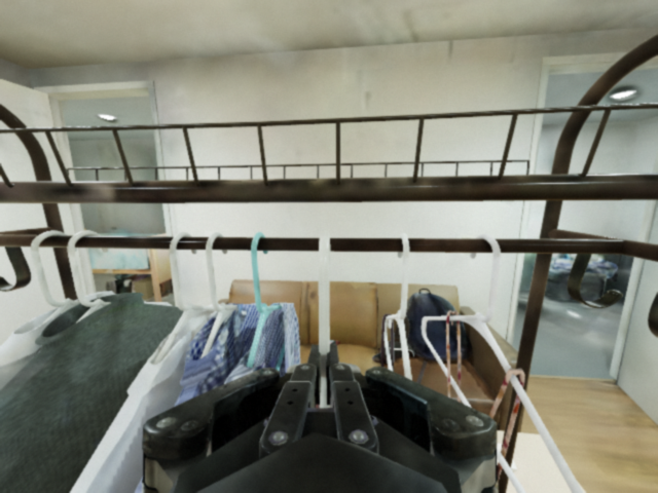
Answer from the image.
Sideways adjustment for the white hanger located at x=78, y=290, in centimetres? 31.9 cm to the left
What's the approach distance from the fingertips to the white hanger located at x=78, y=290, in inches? 5.7 in
